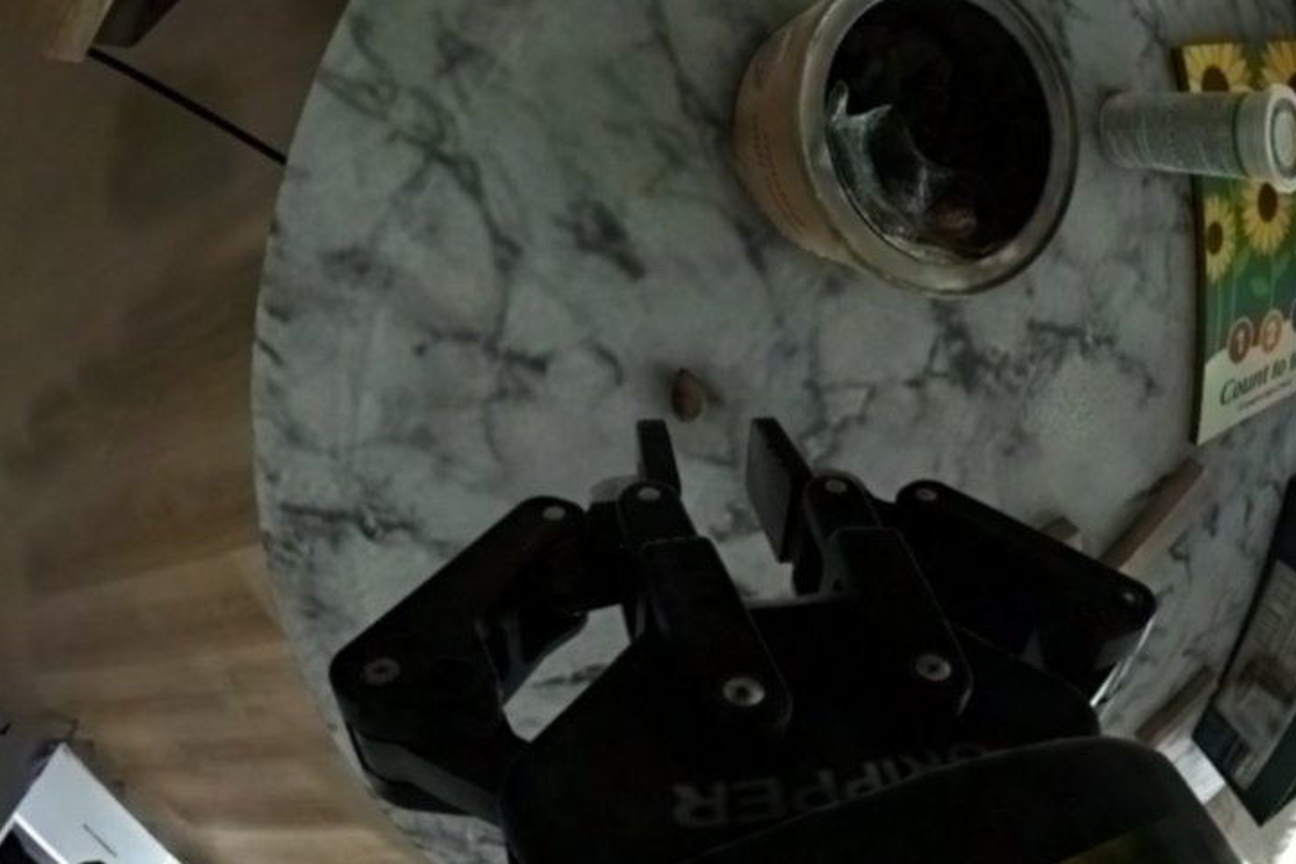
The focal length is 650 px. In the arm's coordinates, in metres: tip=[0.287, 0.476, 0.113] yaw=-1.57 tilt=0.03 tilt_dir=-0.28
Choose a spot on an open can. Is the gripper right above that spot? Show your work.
Open can: at (979, 138)
Going straight down, the gripper lands at: (679, 394)
Gap right in the picture: about 0.096 m
Gap up in the picture: about 0.088 m
Picture right, in the arm's axes = (cos(yaw), sin(yaw)) = (cos(-1.57), sin(-1.57)) = (0.001, -1.000)
Picture up, in the arm's axes = (-sin(yaw), cos(yaw)) = (1.000, 0.001)
Move = gap right * picture right + gap up * picture up = 0.096 * (0.001, -1.000) + 0.088 * (1.000, 0.001) = (0.088, -0.096) m
Target = tip + move = (0.287, 0.476) + (0.088, -0.096) = (0.375, 0.380) m
Distance to move = sqrt(0.088^2 + (-0.096)^2) = 0.130 m
Lined up (within 0.02 m)? 0.130 >= 0.02, so no
